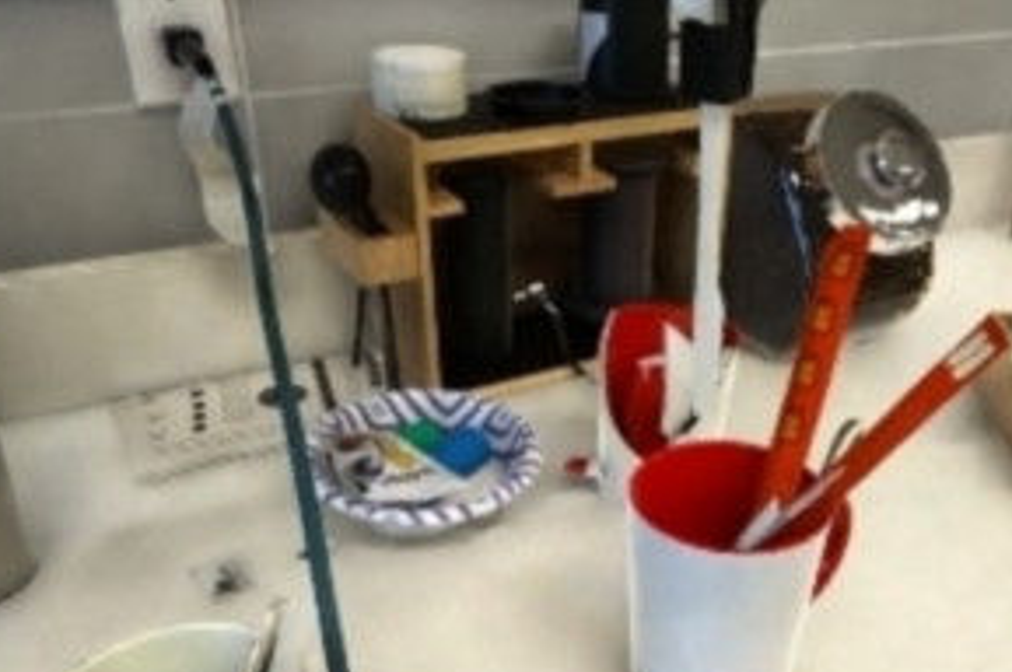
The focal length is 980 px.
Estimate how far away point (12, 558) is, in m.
0.53
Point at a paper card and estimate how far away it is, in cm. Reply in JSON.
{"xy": [218, 414], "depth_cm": 70.6}
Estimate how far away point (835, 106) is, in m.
0.73
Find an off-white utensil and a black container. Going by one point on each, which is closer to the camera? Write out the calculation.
Off-white utensil: pixel (709, 232), depth ≈ 36.4 cm
Black container: pixel (642, 26), depth ≈ 69.5 cm
Comparison: 36.4 < 69.5
Closer: off-white utensil
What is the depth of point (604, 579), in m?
0.56
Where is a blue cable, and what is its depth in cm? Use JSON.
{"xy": [211, 162], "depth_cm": 63.6}
